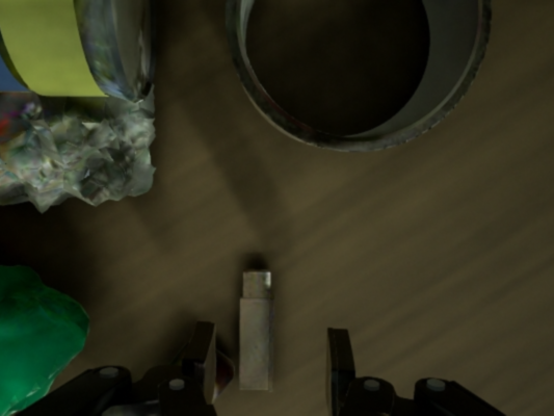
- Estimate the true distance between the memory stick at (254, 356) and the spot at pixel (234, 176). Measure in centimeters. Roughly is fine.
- About 8cm
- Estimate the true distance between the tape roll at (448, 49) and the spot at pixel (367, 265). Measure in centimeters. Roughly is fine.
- About 9cm
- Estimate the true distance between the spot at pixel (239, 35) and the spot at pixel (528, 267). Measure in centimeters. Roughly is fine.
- About 16cm
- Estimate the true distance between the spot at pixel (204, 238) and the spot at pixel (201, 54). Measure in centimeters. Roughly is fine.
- About 8cm
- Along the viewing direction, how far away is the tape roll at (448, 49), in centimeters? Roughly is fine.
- About 20cm
